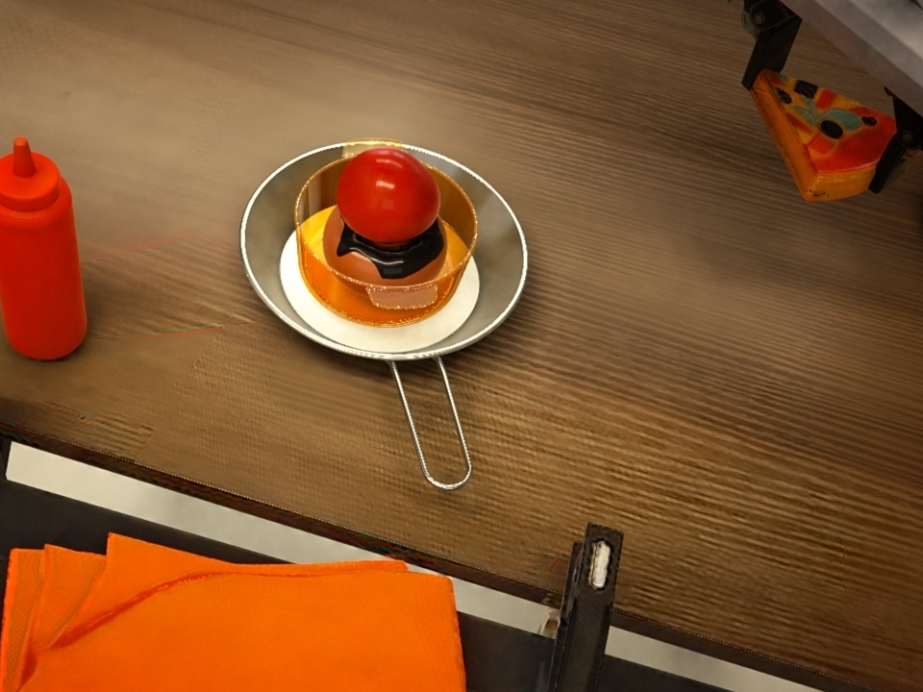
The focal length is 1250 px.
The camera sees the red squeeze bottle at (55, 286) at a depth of 20.5 inches.
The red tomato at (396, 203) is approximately 1.8 inches in width.
